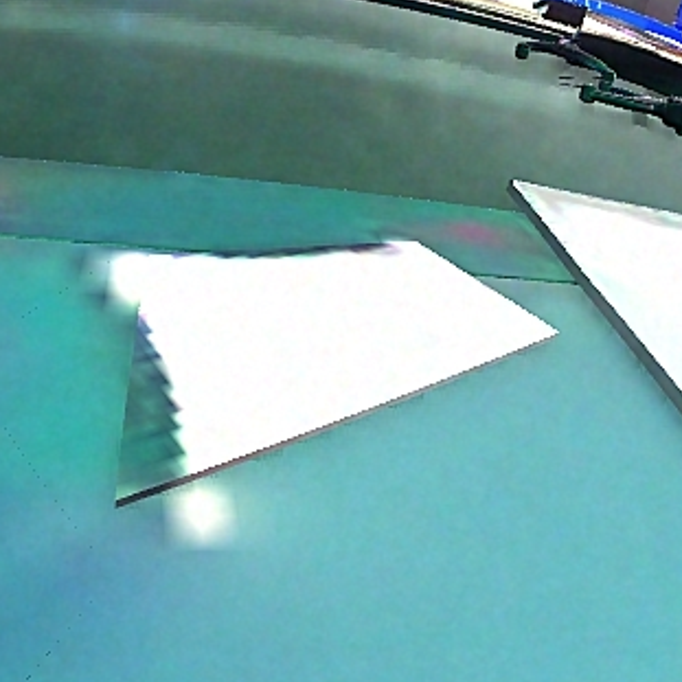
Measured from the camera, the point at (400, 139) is 253mm away.
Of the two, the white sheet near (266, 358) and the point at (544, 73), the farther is the point at (544, 73).
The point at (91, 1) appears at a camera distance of 349mm.
